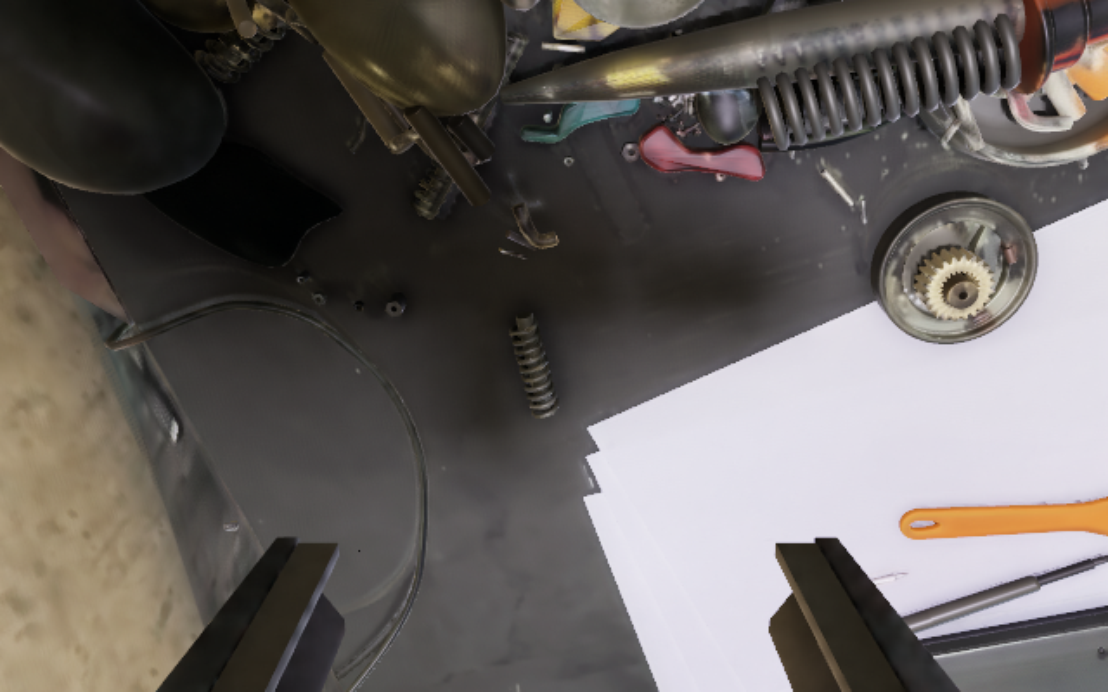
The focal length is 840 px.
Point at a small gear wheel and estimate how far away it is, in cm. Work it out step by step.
Pixel: (944, 294)
Edge pixels: (924, 260), (984, 308)
Size in the image = √((984 - 924)² + (308 - 260)²) = 77 px
Actual size ≈ 3.2 cm
Distance = focal length · actual size / size in the image = 840 · 3.2 / 77 = 34.9 cm
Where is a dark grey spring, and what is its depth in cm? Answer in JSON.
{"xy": [532, 348], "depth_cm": 38.3}
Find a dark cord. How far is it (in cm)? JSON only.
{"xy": [343, 343], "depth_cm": 39.4}
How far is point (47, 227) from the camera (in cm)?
38.7
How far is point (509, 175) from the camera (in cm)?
36.8
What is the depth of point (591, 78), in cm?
31.2
